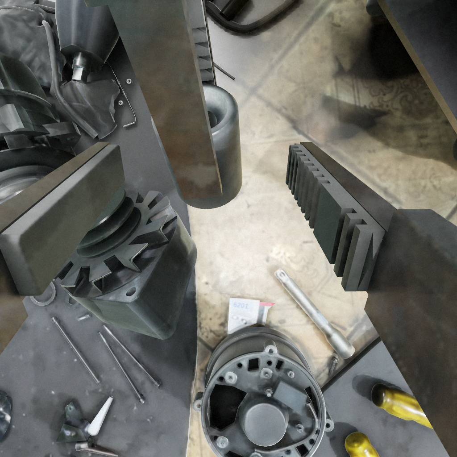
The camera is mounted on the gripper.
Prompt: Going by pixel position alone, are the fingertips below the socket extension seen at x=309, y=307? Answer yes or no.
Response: No.

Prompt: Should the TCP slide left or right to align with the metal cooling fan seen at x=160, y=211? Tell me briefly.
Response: I'm going with left.

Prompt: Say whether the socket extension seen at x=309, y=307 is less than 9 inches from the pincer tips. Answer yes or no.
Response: No

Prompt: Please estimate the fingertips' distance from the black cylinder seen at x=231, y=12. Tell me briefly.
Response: It measures 16.4 inches.

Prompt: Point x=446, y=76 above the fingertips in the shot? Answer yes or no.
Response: Yes.

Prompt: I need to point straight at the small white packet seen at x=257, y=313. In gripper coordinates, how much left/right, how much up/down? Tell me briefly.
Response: Shift 2.0 inches to the right and 10.1 inches down.

